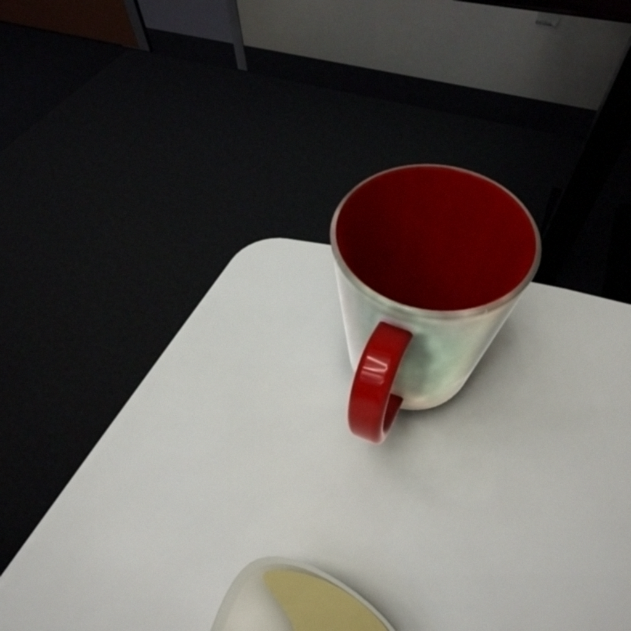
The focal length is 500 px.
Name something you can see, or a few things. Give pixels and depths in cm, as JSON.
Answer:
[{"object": "white mug", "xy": [425, 321], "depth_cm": 19.7}]

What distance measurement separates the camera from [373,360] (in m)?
0.20

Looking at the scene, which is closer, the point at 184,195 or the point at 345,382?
the point at 345,382

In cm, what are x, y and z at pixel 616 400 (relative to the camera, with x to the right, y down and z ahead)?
(17.2, 4.9, 28.8)

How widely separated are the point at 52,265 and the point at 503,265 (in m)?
1.37

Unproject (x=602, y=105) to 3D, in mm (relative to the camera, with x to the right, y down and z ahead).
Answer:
(495, -361, 865)

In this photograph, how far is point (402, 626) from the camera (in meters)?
0.23

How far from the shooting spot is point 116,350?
1.18 meters

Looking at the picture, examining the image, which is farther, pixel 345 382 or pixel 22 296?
pixel 22 296

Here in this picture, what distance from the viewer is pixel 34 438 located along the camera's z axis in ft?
3.49

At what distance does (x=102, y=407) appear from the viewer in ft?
3.60

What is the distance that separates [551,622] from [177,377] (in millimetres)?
233

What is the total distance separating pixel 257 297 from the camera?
1.125ft

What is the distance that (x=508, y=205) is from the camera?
0.23 m

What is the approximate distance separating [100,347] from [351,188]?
0.81 m

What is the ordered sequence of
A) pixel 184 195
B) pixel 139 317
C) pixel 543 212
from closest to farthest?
pixel 139 317 → pixel 543 212 → pixel 184 195

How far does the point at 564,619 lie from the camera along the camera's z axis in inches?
9.01

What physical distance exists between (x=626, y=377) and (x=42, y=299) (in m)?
1.32
